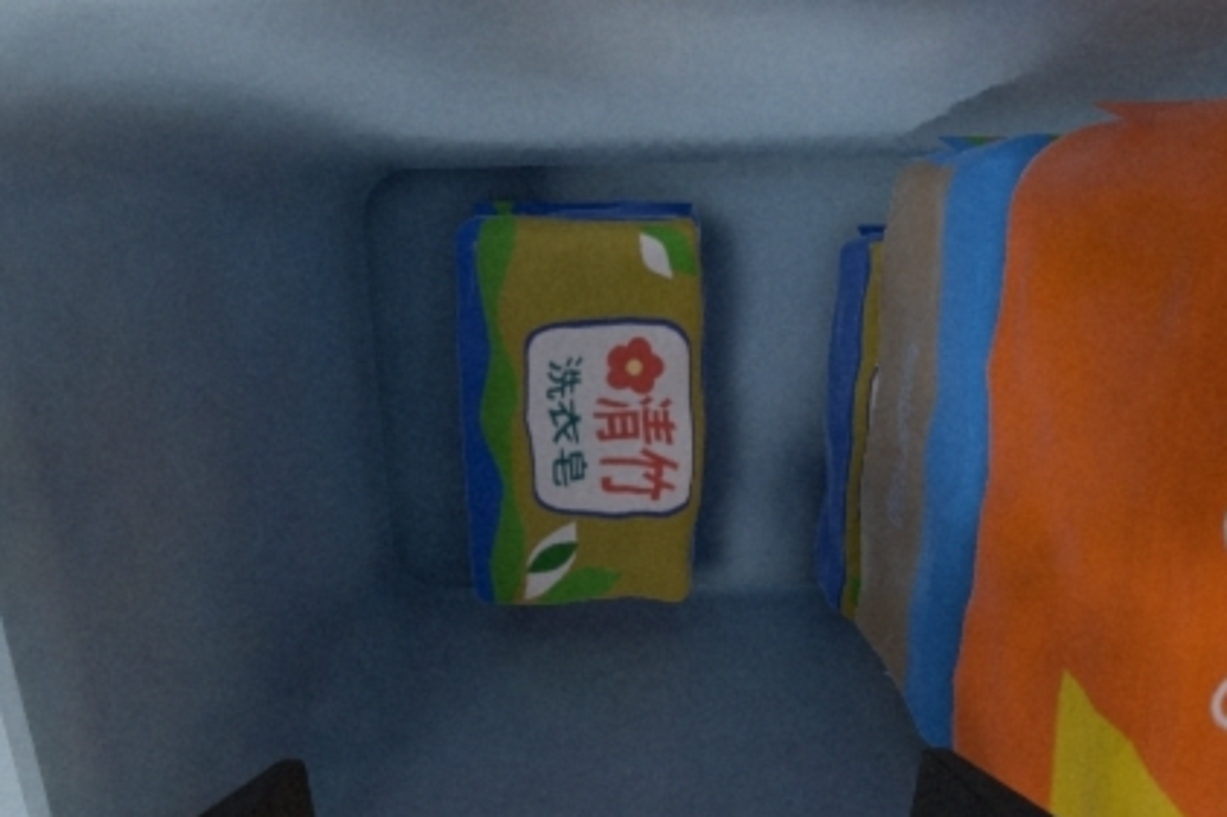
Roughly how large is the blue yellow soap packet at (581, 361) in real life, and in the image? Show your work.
Real span ≈ 11.0 cm
Edges: (581, 204), (581, 598)
Span in pixels = 598 − 204 = 394 px
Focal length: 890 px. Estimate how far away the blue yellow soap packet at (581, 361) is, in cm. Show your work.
Distance = focal length × real span ÷ span in pixels = 890 × 11.0 ÷ 394 = 24.8 cm
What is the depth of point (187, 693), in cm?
17.3
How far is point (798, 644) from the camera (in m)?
0.262
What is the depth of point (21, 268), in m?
0.128
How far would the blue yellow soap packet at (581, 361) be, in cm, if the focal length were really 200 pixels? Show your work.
Distance = focal length × real span ÷ span in pixels = 200 × 11.0 ÷ 394 = 5.6 cm
